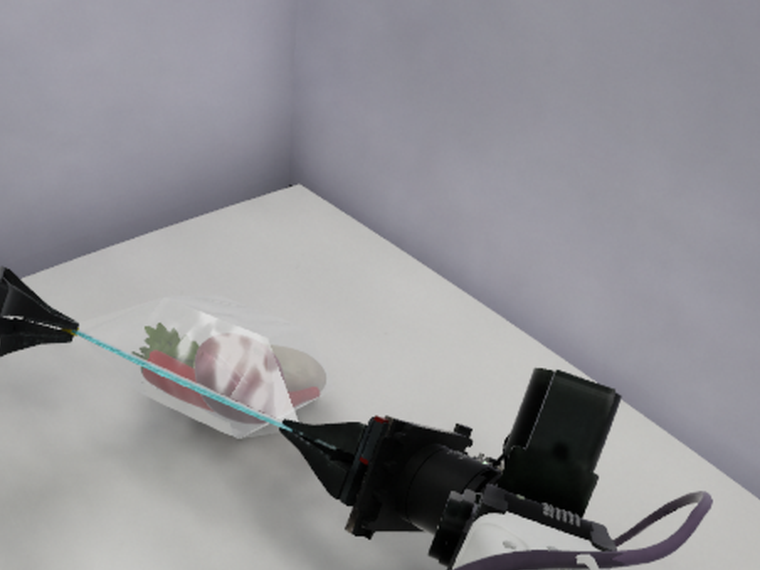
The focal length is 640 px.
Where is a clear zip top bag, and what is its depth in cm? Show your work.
Position in the image: (175, 335)
Endpoints: (97, 317), (315, 399)
Apparent span = sqrt((315 - 97)^2 + (399 - 317)^2) = 233 px
Physical span ≈ 20.3 cm
Depth = focal length * physical span / apparent span = 640 * 20.3 / 233 = 55.8 cm
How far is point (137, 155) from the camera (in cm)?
84.8
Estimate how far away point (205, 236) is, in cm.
88.3
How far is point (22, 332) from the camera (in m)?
0.439
